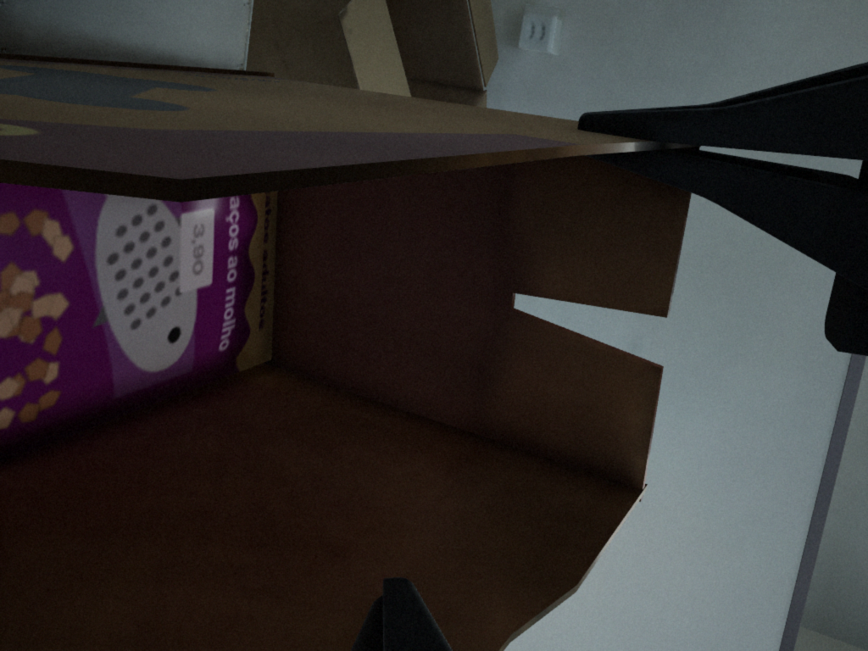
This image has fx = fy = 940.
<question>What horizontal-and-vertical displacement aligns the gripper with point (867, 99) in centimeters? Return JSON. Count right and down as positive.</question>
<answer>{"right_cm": 9.6, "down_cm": -4.1}</answer>
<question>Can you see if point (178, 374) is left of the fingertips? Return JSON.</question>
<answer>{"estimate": true}</answer>
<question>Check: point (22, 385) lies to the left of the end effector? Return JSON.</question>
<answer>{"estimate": true}</answer>
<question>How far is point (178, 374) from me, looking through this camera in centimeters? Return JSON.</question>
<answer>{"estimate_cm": 28.9}</answer>
